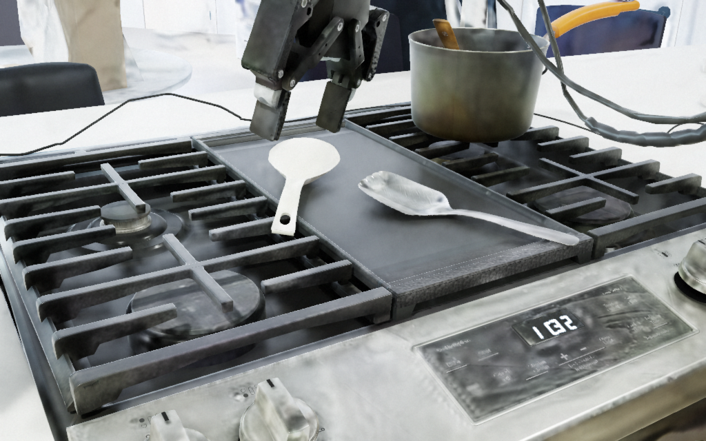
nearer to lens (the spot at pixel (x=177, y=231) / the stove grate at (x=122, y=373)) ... The stove grate at (x=122, y=373)
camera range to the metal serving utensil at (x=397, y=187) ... 81 centimetres
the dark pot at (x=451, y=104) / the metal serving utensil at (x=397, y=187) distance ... 20 centimetres
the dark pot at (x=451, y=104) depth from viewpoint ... 95 centimetres
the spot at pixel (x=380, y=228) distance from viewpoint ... 74 centimetres
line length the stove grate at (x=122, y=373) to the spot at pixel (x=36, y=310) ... 15 centimetres
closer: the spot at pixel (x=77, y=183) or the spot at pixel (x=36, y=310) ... The spot at pixel (x=36, y=310)
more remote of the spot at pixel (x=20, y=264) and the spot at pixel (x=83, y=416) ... The spot at pixel (x=20, y=264)
